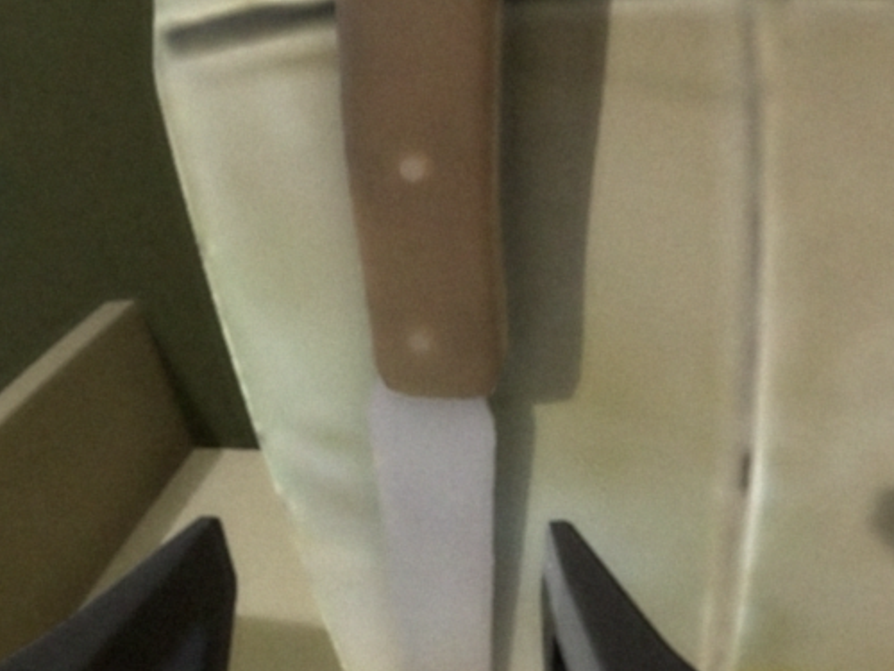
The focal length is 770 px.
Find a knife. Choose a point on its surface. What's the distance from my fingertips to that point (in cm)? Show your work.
Where the fingertips would meet: at (383, 553), depth ≈ 10.2 cm
Knife: at (440, 294), depth ≈ 16.5 cm
Ahead = object depth − fingertip depth = 16.5 − 10.2 = 6.3 cm
Right of the fingertips ≈ 0.6 cm
Down from the fingertips ≈ -4.3 cm
Distance = √(ahead² + right² + down²) = √(6.3² + 0.6² + (-4.3)²) = 7.7 cm
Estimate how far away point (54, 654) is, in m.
0.062
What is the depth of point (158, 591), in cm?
7.6
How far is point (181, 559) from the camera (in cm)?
8.4
